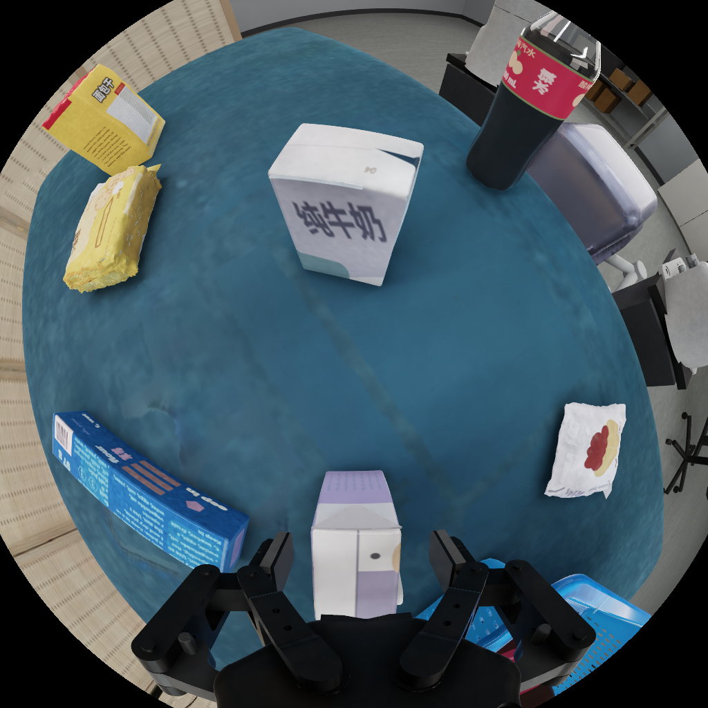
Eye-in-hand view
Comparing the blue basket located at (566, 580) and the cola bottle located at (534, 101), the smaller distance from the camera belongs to the blue basket.
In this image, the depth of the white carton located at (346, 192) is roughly 0.10 metres.
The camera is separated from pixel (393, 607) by 0.09 metres.
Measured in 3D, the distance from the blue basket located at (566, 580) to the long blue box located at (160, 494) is 0.27 metres.
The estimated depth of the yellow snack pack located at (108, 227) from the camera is 0.16 metres.
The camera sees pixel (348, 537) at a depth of 0.10 metres.
